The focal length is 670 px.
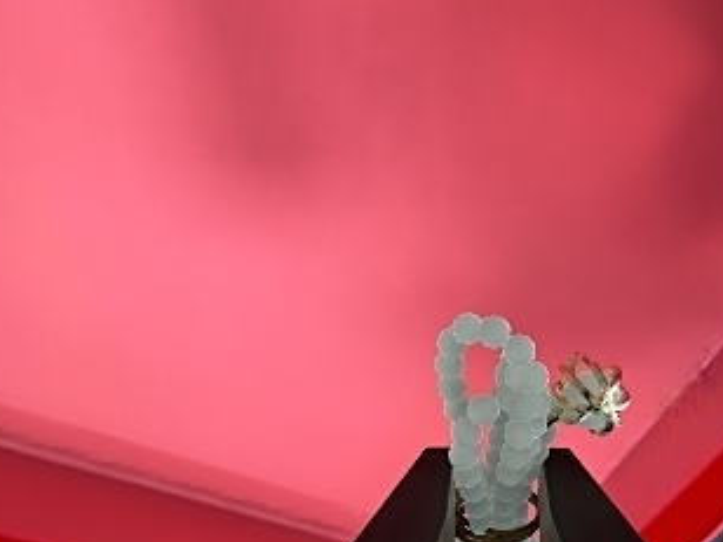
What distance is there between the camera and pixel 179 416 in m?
0.23

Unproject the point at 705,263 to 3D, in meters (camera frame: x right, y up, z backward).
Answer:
(0.094, 0.002, -0.172)

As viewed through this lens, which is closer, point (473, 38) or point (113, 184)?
point (473, 38)

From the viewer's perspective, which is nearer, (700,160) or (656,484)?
(700,160)

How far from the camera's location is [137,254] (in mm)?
200

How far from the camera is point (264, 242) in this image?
19.1 centimetres

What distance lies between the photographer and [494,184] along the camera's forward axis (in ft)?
0.56

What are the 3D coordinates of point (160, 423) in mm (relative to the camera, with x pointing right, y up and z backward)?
(-64, -51, -235)

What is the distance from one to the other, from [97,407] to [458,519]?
0.570 feet

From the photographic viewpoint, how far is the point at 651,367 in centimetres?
19.3

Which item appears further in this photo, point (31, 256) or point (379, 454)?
point (379, 454)

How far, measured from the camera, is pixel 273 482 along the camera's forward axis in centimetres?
24.4

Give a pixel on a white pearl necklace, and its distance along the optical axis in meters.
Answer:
(595, 402), 0.073 meters

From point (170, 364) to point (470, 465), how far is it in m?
0.16

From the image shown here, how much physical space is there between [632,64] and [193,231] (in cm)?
11.9

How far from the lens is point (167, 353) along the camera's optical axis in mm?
217

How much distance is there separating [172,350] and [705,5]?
0.563 feet

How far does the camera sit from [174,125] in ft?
0.58
